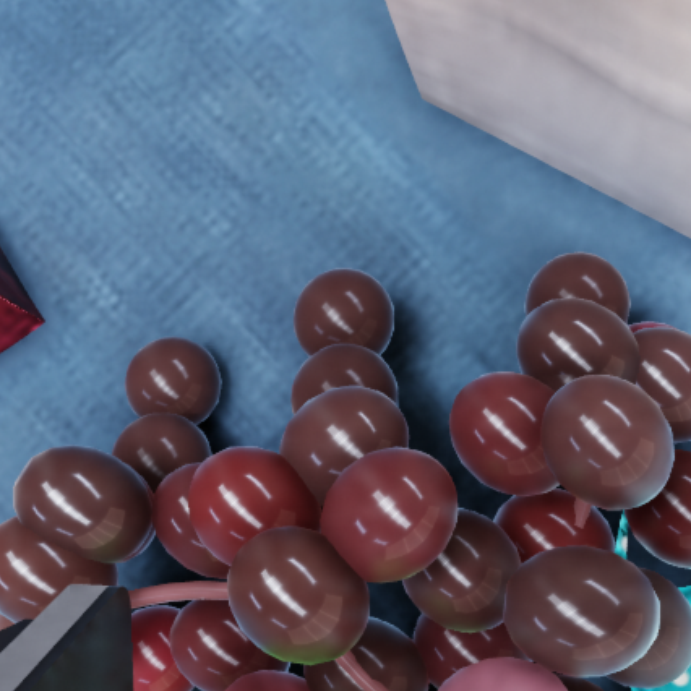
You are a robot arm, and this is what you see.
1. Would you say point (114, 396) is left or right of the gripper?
left
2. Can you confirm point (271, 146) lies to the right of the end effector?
no
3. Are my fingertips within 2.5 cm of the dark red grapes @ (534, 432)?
no
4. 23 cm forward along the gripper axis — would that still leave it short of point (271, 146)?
no
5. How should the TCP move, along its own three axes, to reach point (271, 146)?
left 4.0 cm, up 7.2 cm, forward 10.0 cm
